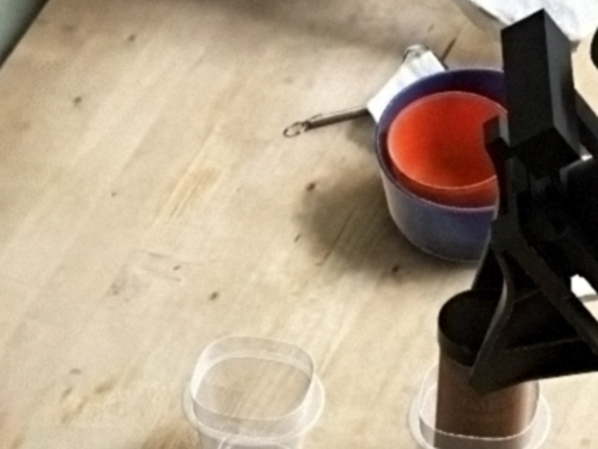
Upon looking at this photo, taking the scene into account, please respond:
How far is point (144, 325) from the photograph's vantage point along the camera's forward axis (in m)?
2.567

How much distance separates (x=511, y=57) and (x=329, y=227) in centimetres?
34.5

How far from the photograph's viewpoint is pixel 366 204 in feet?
8.671

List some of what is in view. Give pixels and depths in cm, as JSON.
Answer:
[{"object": "clear lunchbox", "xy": [262, 408], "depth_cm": 248.9}]

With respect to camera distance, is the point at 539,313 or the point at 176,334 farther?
the point at 176,334

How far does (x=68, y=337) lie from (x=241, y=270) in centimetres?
10.8

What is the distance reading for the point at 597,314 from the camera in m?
2.572

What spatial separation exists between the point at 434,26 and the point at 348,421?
0.343 m

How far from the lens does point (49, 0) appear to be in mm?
2785

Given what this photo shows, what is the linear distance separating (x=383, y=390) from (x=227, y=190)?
187mm

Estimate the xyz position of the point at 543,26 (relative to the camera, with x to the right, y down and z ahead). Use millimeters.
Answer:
(120, -97, 2307)

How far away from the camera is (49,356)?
2549 millimetres

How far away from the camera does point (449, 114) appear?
262.8 centimetres

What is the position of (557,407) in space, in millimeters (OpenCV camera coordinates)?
(139, 98, 2516)

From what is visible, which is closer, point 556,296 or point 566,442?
point 556,296

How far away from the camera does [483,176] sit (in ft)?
8.663

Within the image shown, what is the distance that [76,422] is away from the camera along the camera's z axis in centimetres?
250.9
